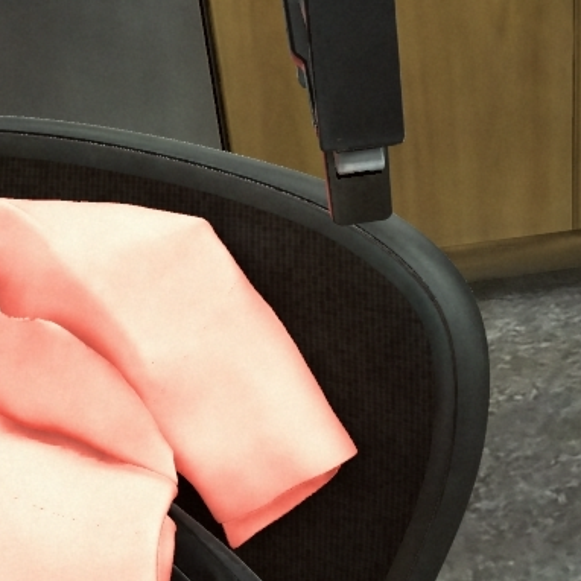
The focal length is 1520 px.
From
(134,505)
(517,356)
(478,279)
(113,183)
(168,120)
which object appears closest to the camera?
(134,505)

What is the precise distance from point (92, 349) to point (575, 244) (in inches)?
63.05

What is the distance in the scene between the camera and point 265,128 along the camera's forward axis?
2.004 metres

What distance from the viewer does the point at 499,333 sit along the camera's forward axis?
7.069ft

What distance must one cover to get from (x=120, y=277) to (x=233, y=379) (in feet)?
0.238

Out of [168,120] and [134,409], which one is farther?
[168,120]

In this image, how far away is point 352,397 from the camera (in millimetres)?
745

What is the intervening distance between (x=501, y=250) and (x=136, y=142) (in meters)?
1.503

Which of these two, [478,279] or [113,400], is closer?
[113,400]

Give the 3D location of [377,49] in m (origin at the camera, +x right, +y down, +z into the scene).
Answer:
(0.026, -0.073, 0.461)

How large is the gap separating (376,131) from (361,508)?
328 mm

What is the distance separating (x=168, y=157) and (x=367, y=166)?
290mm

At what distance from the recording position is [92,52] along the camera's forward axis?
1906 mm

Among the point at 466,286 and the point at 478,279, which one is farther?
the point at 478,279

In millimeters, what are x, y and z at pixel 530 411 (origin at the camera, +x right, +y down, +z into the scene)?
(316, 159, 2017)

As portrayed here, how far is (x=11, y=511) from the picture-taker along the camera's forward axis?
67.8 cm

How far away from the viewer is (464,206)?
2.099 metres

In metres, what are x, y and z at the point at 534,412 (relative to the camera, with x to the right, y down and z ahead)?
(0.321, 0.161, 2.013)

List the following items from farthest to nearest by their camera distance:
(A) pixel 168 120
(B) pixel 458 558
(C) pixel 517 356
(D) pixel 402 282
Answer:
1. (C) pixel 517 356
2. (A) pixel 168 120
3. (B) pixel 458 558
4. (D) pixel 402 282

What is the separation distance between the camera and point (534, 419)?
2.004 metres

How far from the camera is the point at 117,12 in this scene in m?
1.876

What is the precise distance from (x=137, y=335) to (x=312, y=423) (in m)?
0.095

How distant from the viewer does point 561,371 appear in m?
2.075
